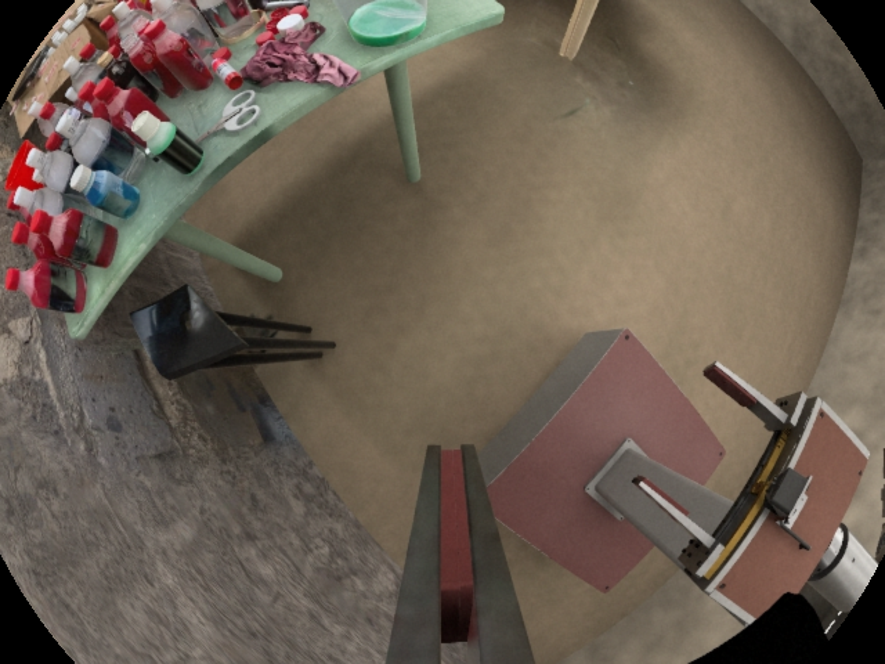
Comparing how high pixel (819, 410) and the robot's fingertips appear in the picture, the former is higher.
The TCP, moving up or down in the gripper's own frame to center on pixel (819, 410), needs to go 21 mm down.
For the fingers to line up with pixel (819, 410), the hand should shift 254 mm right.
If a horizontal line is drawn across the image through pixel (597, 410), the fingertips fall below it.
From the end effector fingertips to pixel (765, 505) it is 208 mm.
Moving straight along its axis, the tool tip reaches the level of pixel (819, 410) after 36 mm.
